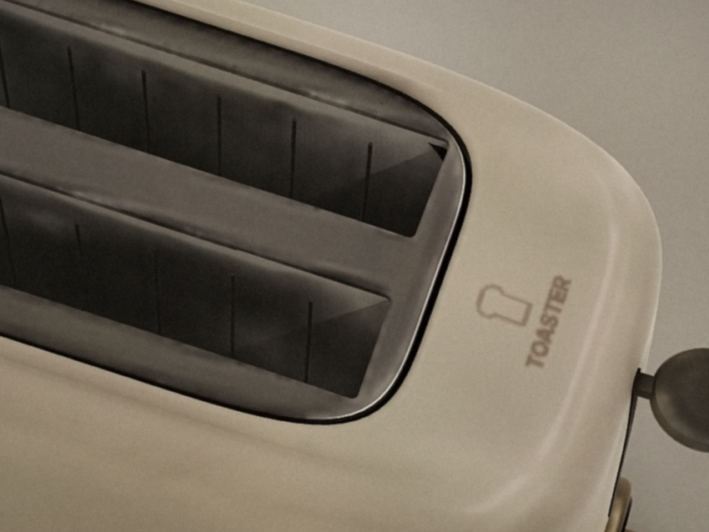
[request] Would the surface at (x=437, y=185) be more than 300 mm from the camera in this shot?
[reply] yep
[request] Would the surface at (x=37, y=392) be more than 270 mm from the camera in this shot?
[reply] yep
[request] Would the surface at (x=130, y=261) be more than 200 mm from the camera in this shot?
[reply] yep
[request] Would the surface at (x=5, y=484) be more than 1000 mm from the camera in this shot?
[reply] nope
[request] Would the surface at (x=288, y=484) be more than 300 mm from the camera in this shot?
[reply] yep
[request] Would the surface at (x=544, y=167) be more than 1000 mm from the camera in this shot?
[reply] nope
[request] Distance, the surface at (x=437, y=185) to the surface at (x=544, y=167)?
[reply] 24 mm
